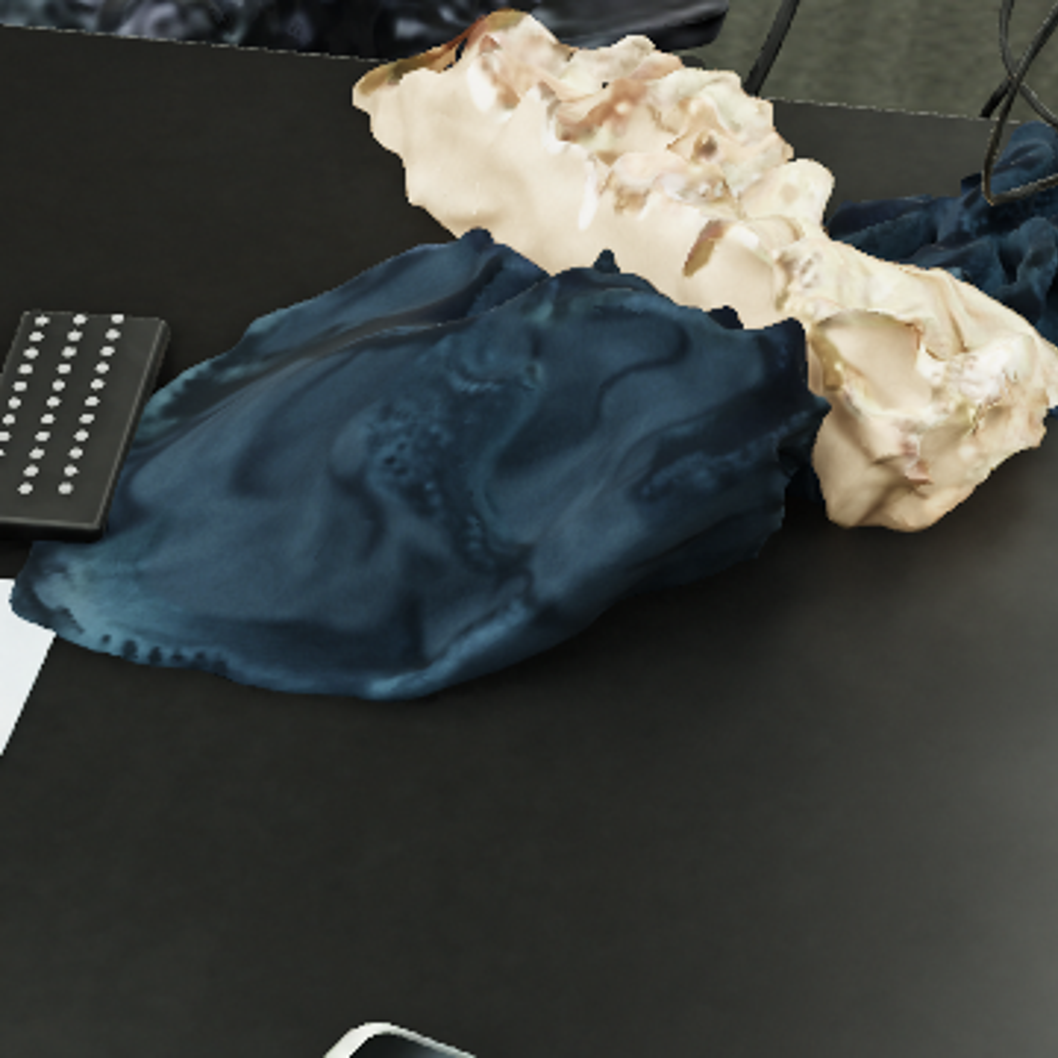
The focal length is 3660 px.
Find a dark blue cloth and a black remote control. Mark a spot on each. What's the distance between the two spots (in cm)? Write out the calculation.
Dark blue cloth: pixel (504, 395), depth ≈ 148.5 cm
Black remote control: pixel (51, 459), depth ≈ 154.8 cm
Difference across the image ≈ 20.0 cm
Depth difference = 154.8 − 148.5 = 6.3 cm
Straight-line distance = √(difference across the image² + depth difference²) = √(20.0² + 6.3²) = 21.0 cm
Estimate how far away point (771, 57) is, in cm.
191.8
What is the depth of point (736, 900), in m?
1.396
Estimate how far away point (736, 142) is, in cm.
165.4
